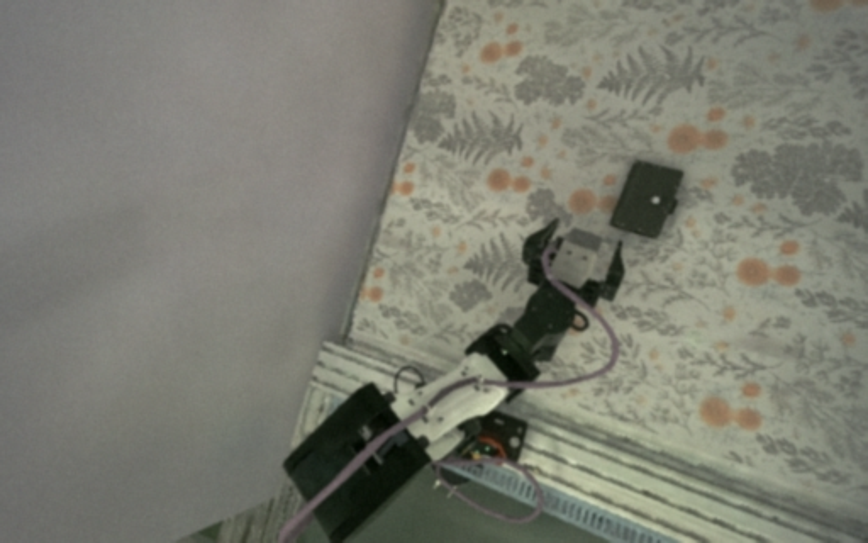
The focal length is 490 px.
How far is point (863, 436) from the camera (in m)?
0.62
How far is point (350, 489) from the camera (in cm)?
44.0
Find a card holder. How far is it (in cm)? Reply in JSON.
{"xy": [645, 189], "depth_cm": 74.1}
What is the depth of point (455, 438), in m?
0.64
